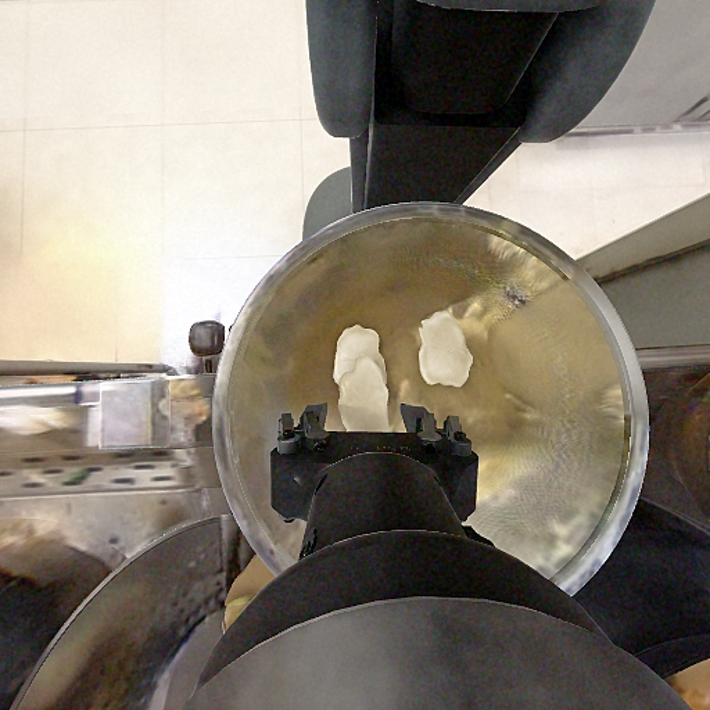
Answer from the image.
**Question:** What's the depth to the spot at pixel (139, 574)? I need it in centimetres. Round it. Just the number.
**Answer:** 26

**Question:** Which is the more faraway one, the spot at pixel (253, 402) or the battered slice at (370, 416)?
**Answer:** battered slice at (370, 416)

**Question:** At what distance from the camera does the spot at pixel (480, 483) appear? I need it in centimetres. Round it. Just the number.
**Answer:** 25

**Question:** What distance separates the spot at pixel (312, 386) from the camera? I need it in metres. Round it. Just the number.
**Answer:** 0.26

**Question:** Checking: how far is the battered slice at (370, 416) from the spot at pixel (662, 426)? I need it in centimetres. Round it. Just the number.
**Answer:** 37

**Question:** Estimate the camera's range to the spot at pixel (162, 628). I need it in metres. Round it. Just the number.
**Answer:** 0.28

